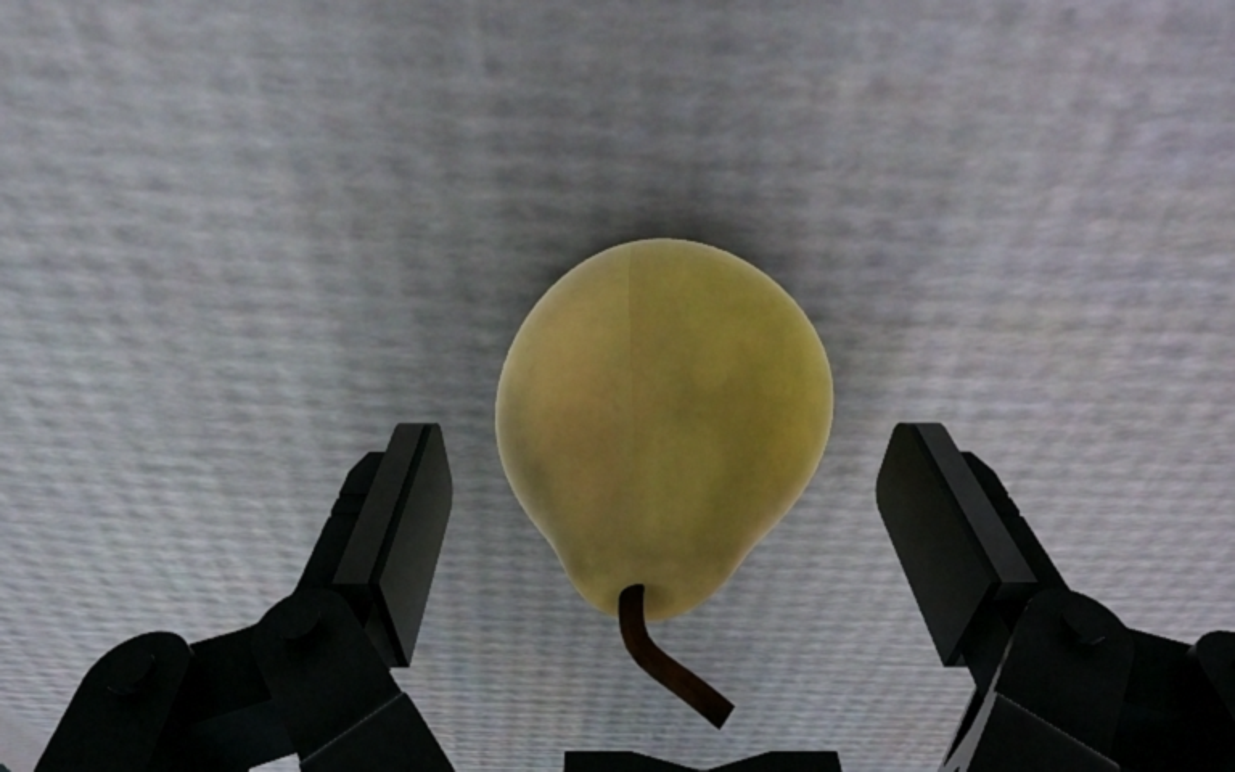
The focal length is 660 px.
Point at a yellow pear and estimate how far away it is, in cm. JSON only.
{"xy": [652, 383], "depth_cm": 11.1}
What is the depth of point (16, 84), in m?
0.139
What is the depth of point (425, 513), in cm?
11.4
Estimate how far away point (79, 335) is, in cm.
17.8
